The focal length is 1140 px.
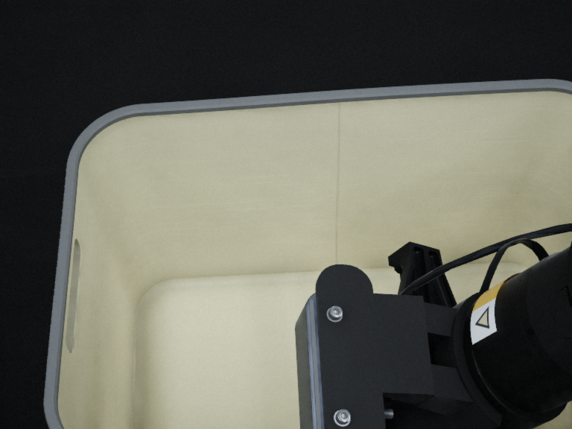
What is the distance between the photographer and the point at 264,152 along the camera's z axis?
76.1 cm

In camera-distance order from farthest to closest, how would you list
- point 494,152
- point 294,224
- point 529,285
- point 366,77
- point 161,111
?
point 366,77
point 294,224
point 494,152
point 161,111
point 529,285

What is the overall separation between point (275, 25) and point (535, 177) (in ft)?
1.120

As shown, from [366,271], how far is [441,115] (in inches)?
7.13

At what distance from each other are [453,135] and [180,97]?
0.319 meters

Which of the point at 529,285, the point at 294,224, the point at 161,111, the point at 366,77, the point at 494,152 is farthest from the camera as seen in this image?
the point at 366,77

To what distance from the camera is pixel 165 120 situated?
73.1cm

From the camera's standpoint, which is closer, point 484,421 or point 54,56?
point 484,421

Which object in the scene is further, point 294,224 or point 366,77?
point 366,77

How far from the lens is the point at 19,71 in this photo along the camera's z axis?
1018mm

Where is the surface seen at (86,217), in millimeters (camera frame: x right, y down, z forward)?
(-127, 2, 721)

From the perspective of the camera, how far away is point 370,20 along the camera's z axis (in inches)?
41.03

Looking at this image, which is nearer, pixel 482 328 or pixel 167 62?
pixel 482 328

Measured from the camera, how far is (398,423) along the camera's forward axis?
0.506m

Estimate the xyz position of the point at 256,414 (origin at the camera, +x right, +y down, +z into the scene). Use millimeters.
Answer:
(-21, 144, 818)

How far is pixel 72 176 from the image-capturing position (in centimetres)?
69.5

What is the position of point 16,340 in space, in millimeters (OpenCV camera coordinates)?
(-205, 96, 864)

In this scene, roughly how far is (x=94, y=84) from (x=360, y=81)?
0.770 feet

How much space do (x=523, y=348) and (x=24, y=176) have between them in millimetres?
594

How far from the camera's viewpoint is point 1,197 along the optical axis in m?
0.940

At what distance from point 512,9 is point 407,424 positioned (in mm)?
630

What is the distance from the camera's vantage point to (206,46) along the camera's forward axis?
103.0 centimetres

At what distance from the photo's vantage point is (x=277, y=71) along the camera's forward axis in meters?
1.010
